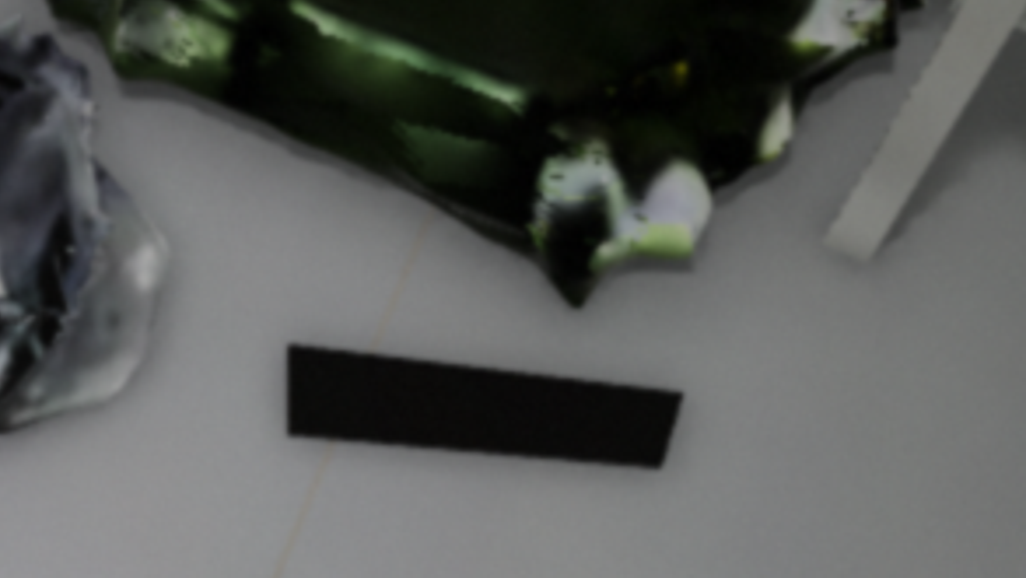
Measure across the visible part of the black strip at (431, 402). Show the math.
True span ≈ 10.3 cm
Opposite edges: (287, 389), (675, 425)
Apparent span = sqrt((675 - 287)^2 + (425 - 389)^2) = 390 px
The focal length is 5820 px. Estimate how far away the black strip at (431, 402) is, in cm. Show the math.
Depth = focal length * true span / apparent span = 5820 * 10.3 / 390 = 153.7 cm
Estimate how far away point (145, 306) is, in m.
1.530
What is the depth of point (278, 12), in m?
1.504
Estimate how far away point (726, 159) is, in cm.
152.1
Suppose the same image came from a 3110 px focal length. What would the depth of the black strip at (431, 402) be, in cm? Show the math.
Depth = focal length * true span / apparent span = 3110 * 10.3 / 390 = 82.1 cm
